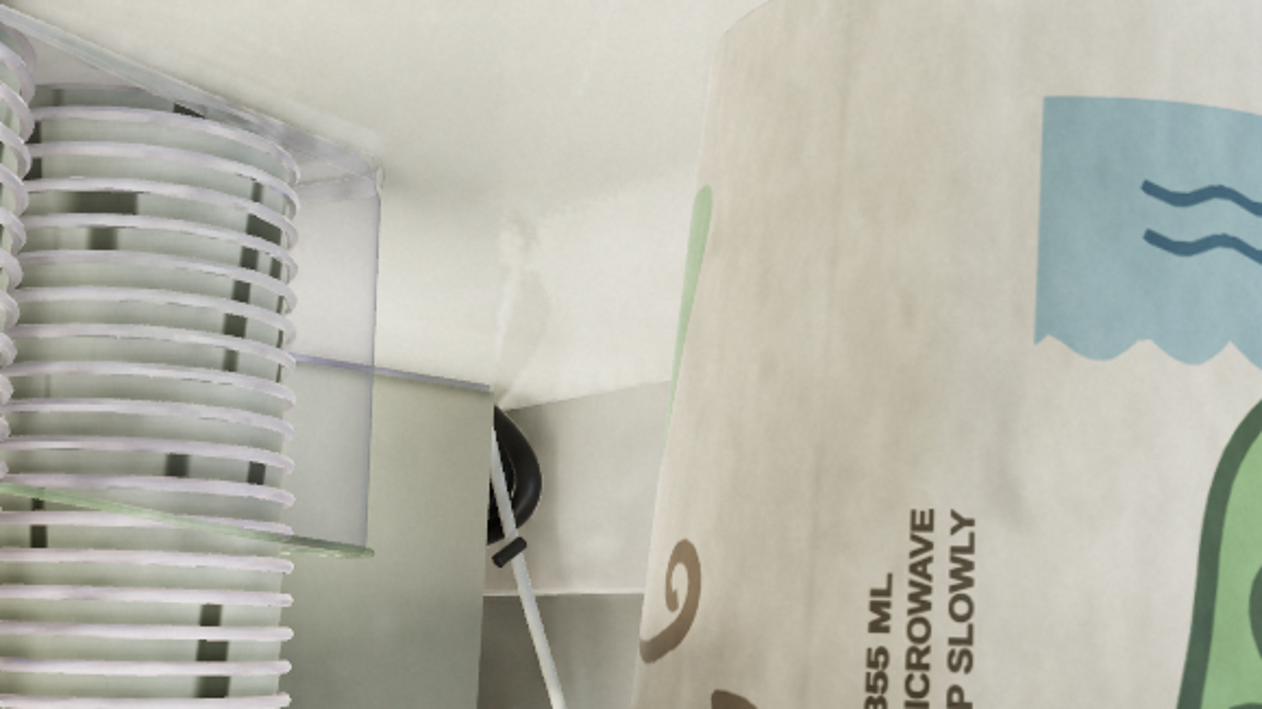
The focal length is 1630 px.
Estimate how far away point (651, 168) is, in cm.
47.9
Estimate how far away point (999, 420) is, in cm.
12.6
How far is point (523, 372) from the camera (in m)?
0.825
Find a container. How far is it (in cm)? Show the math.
Pixel: (257, 390)
Opposite edges: (180, 526), (192, 85)
Span in pixels = √((192 − 180)² + (526 − 85)²) = 441 px
Physical span ≈ 11.4 cm
Distance = focal length × physical span ÷ span in pixels = 1630 × 11.4 ÷ 441 = 42.1 cm
